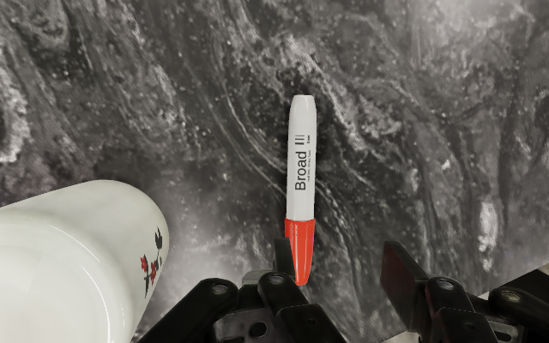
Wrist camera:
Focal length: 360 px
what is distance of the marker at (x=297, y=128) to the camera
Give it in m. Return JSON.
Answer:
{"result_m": 0.246}
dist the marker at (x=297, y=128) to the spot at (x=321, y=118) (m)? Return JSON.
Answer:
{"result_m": 0.024}
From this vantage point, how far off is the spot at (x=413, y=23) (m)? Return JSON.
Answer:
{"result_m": 0.250}
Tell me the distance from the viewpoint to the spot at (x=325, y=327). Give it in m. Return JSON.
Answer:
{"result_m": 0.087}
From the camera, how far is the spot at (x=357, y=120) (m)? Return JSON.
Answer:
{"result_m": 0.260}
